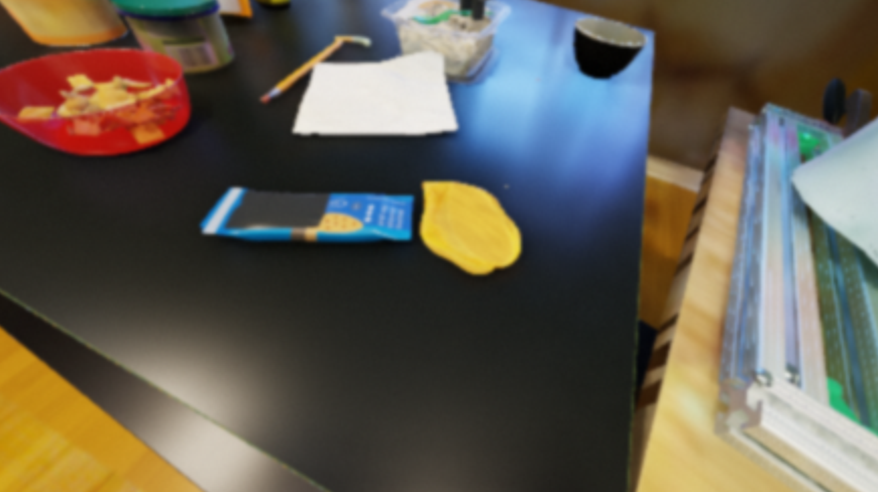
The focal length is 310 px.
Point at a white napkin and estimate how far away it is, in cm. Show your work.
Position in the image: (404, 89)
Endpoints: (307, 91), (448, 91)
Span in the image = 448 − 307 = 141 px
Actual span ≈ 16.6 cm
Depth = focal length × actual span / span in the image = 310 × 16.6 / 141 = 36.5 cm
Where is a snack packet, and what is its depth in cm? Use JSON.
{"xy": [394, 218], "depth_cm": 23.9}
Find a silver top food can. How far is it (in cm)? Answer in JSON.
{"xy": [89, 25], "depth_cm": 36.0}
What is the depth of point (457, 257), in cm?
23.0
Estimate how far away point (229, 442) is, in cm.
36.1
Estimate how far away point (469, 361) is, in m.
0.187
